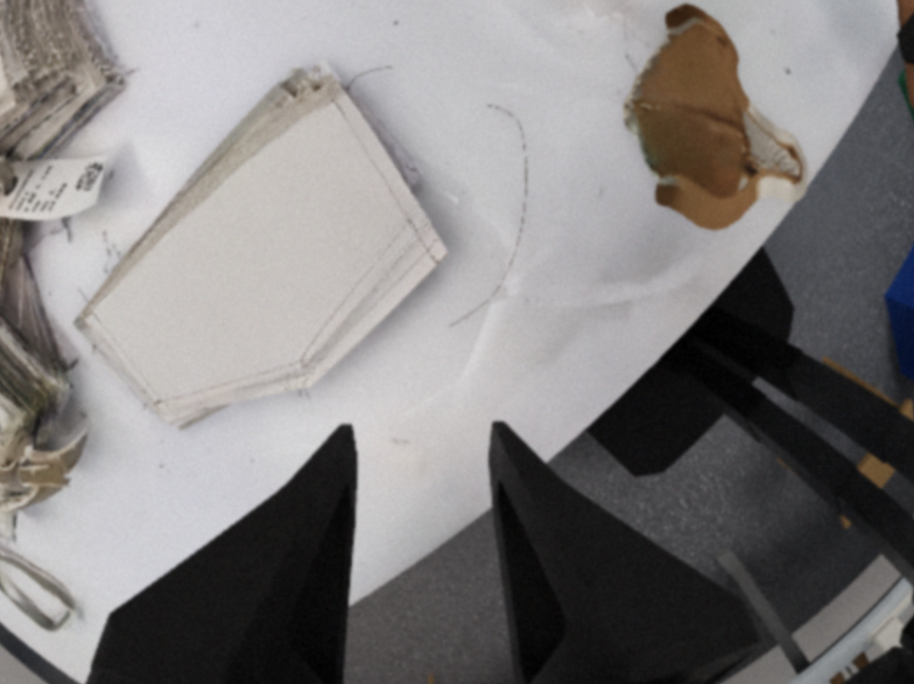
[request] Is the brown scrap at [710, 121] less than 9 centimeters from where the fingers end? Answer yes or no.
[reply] no
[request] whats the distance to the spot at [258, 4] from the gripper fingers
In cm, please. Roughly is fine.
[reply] The spot at [258, 4] is 19 centimeters away.
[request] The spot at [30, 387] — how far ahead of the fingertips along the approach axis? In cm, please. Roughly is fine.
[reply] 6 centimeters or so.
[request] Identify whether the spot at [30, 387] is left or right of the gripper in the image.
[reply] Left, no doubt.
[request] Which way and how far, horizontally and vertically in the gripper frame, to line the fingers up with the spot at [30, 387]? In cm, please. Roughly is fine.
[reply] The gripper should go 22 centimeters left and 4 centimeters down.
